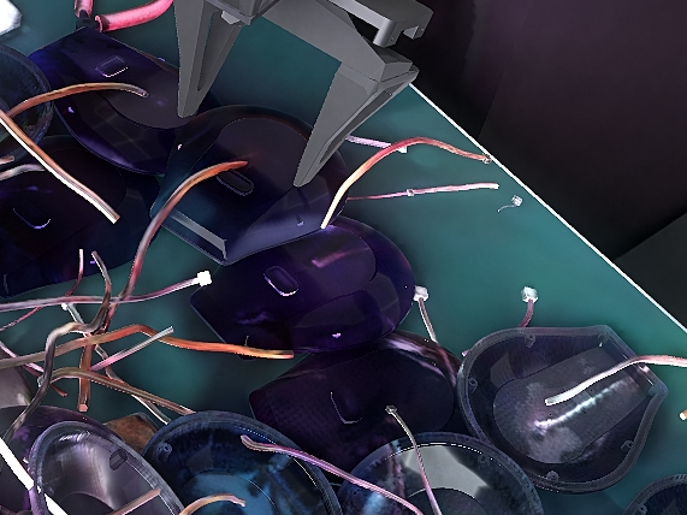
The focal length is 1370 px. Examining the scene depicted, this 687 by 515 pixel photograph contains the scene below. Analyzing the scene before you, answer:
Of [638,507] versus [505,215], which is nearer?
[638,507]

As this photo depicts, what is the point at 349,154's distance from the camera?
0.789m

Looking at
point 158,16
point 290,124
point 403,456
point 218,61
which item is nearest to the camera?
point 403,456

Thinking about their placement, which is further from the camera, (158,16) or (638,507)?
(158,16)

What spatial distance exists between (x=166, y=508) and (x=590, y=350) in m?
0.270

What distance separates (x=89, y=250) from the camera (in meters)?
0.692

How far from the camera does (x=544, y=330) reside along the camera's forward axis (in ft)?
2.345

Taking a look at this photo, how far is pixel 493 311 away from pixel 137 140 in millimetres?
211

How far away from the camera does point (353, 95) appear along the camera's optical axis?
629 mm

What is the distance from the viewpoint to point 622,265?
4.848ft

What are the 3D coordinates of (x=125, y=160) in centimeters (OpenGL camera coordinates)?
(-11.5, 5.1, -72.6)

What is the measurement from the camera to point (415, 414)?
662 mm

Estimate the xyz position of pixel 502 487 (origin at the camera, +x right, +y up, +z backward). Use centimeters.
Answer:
(7.2, -10.5, -62.4)

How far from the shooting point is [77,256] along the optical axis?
2.259 feet

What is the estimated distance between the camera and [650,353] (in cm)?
73.9

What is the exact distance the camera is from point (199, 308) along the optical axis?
0.685 m

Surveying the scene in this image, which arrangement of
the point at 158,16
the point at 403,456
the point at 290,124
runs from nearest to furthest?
the point at 403,456, the point at 290,124, the point at 158,16

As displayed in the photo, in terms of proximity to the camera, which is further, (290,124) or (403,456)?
(290,124)

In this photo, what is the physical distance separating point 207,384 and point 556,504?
17.9 cm

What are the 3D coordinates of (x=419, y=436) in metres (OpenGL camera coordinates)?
(0.035, -0.083, -0.639)

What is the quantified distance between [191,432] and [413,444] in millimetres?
102

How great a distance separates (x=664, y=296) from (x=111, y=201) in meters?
0.885

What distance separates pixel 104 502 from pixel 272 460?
101mm
